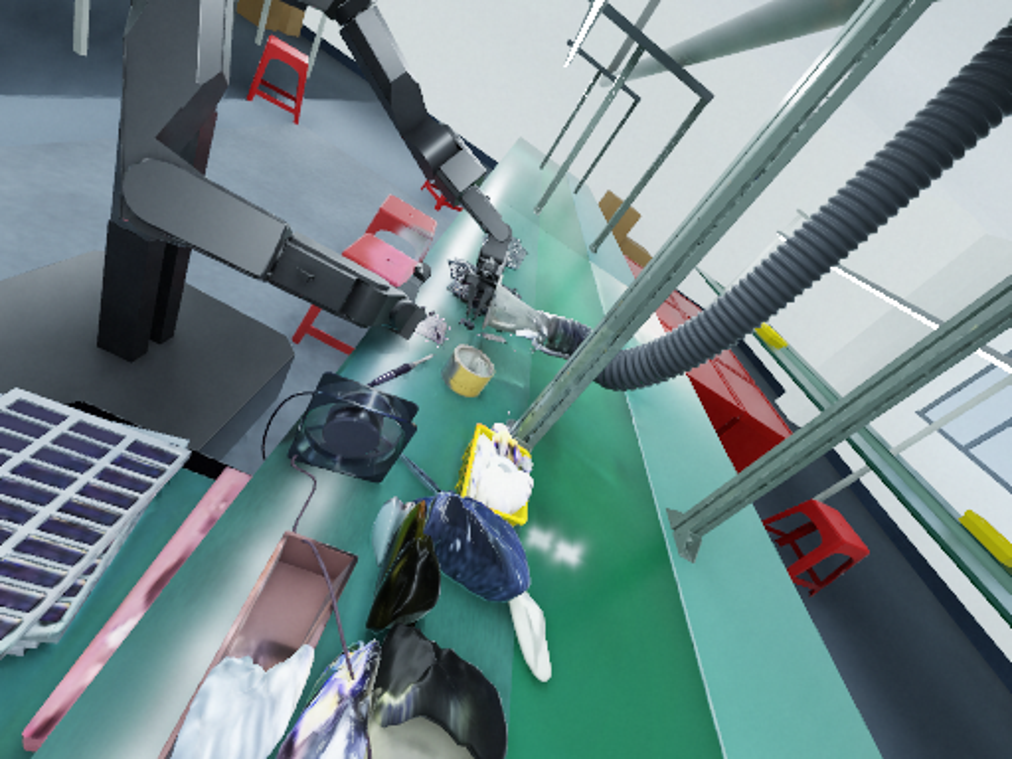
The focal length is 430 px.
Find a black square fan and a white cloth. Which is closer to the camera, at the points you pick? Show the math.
Black square fan: pixel (360, 437), depth ≈ 53.8 cm
White cloth: pixel (518, 489), depth ≈ 64.4 cm
Comparison: 53.8 < 64.4
Closer: black square fan
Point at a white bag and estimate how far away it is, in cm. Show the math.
Location: (259, 710)
Opposite edges: (201, 685), (288, 722)
Apparent span = √((288 - 201)² + (722 - 685)²) = 95 px
True span ≈ 6.8 cm
Distance from the camera = focal length × true span / apparent span = 430 × 6.8 / 95 = 30.8 cm
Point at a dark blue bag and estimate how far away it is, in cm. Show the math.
Location: (501, 562)
Opposite edges: (451, 490), (501, 602)
Apparent span = √((501 - 451)² + (602 - 490)²) = 123 px
True span ≈ 15.3 cm
Distance from the camera = focal length × true span / apparent span = 430 × 15.3 / 123 = 53.5 cm
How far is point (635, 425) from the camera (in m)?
1.174
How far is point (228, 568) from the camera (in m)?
0.426
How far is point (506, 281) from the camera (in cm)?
144.5
